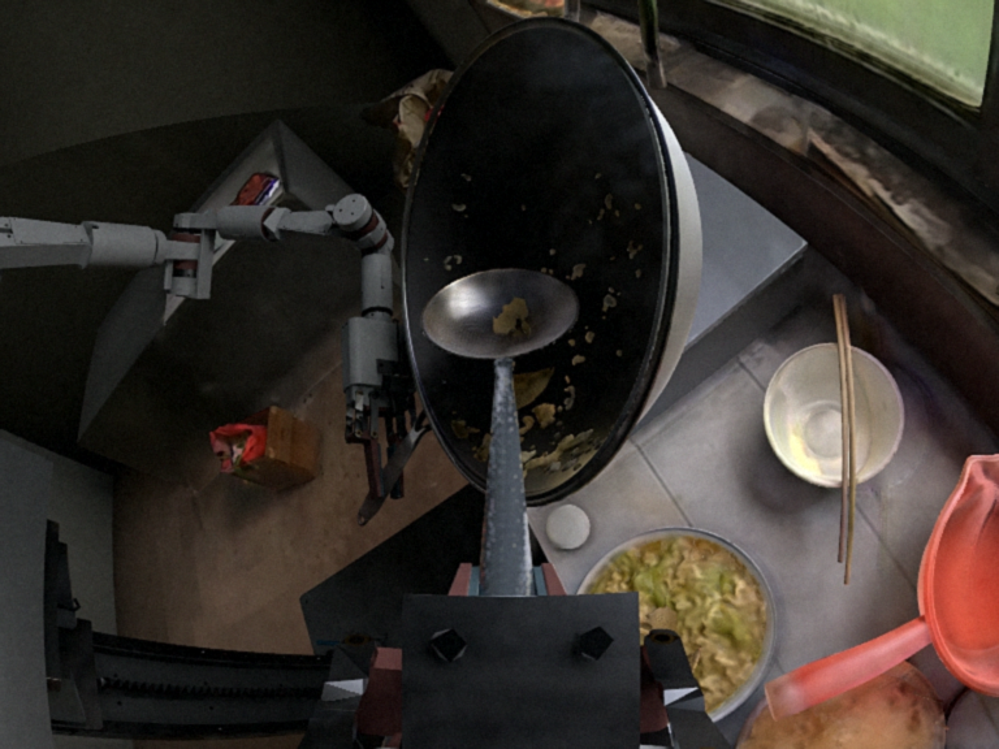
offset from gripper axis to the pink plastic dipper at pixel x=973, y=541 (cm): 41.4 right, 6.9 down
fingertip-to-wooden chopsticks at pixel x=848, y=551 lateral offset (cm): 26.6 right
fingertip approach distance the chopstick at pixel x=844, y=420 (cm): 18.2
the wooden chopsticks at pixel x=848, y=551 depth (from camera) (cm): 31.7
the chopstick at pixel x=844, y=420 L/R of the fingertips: right
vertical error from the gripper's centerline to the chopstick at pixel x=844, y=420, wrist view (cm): 3.9 up
